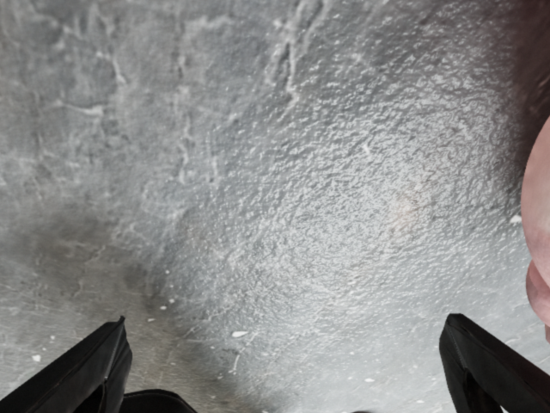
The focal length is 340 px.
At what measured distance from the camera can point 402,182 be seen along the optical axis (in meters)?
0.14

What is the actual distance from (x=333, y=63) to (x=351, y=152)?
0.04 meters

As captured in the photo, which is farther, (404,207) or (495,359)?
(404,207)

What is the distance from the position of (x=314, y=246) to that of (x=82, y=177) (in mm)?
105

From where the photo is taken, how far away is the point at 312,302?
0.19 meters

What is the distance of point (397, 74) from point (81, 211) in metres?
0.14

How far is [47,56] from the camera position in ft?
0.37

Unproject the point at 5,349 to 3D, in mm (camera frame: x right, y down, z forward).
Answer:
(-157, 83, 212)

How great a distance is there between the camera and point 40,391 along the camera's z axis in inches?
2.81

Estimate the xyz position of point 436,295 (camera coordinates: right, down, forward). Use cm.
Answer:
(9.1, 5.0, 18.8)

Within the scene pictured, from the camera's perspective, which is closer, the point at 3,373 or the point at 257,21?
the point at 257,21

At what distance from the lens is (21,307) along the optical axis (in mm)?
190

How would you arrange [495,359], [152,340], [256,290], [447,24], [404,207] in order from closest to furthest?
[495,359] → [447,24] → [404,207] → [256,290] → [152,340]

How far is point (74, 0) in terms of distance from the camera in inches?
4.09

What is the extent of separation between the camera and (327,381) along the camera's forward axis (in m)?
0.24

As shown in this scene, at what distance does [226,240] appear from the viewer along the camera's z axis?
0.16m

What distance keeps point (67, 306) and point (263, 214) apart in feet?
0.40

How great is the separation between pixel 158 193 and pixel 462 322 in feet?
0.40

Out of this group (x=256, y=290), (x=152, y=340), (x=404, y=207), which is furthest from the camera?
(x=152, y=340)

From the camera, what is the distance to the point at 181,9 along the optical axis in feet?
0.34

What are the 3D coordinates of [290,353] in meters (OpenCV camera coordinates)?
(0.010, 0.093, 0.220)

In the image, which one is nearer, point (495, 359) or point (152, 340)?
point (495, 359)

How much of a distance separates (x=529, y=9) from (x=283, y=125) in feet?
0.30
